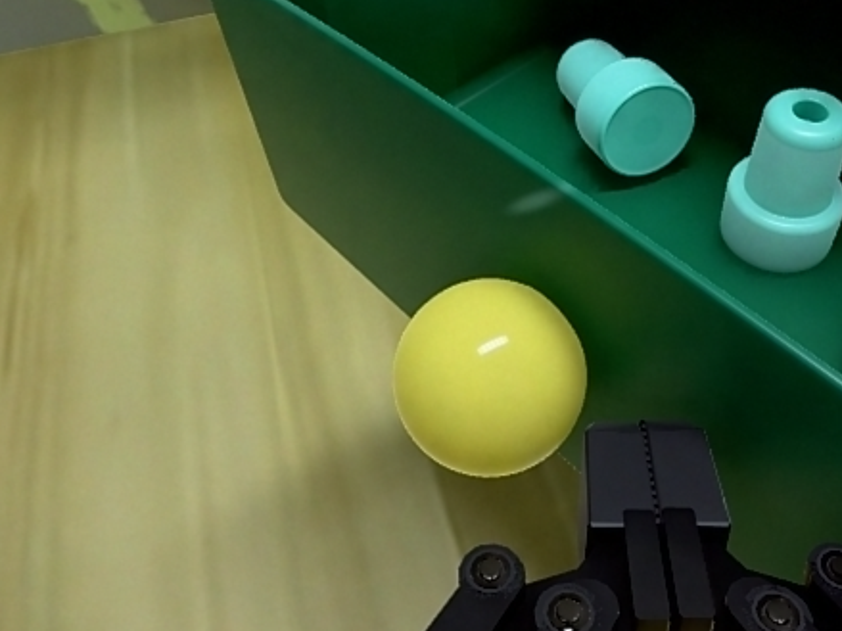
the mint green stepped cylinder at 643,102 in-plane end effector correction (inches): right: 0.5, up: 0.5
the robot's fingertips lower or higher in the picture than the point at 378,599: higher
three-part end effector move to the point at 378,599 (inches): left: 2.7, down: 7.0, forward: 3.7
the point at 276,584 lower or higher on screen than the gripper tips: lower
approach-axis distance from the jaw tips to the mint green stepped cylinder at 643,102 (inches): 3.6
